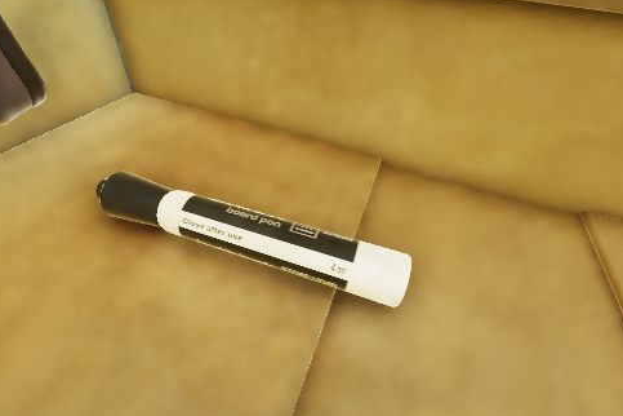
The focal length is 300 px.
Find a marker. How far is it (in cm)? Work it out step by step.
Pixel: (363, 265)
Endpoints: (161, 201), (407, 283)
Apparent span = sqrt((407 - 161)**2 + (283 - 201)**2) = 259 px
Actual span ~ 9.0 cm
Depth = focal length * actual span / apparent span = 300 * 9.0 / 259 = 10.4 cm
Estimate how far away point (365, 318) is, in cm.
10.4
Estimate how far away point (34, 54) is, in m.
0.149
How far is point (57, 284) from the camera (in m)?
0.099
